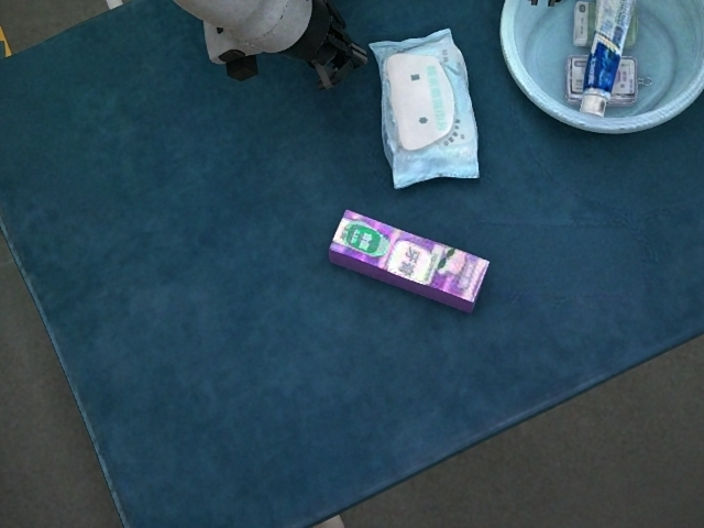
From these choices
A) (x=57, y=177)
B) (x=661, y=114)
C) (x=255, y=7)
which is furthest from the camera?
(x=57, y=177)

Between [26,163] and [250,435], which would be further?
[26,163]

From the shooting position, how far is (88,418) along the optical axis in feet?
5.083

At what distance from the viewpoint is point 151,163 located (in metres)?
1.640

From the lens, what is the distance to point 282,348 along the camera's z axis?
1565mm

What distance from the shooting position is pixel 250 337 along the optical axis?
1570 mm

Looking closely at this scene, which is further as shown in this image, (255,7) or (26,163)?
(26,163)

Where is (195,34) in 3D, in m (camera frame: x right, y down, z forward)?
(-0.201, -0.294, 1.690)

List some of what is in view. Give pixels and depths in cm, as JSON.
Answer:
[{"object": "purple toothpaste box", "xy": [443, 267], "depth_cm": 154.2}]

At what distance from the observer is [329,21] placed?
1453 millimetres

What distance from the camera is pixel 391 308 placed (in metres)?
1.574

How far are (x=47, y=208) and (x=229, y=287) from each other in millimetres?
251

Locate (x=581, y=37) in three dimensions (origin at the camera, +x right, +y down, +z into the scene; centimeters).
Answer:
(28.5, -28.1, 163.8)

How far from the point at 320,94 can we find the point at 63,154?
33.1 centimetres

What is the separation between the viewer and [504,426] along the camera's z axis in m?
1.529

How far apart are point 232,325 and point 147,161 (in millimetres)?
239

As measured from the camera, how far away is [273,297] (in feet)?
5.196

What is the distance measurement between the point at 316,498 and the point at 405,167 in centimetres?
40.7
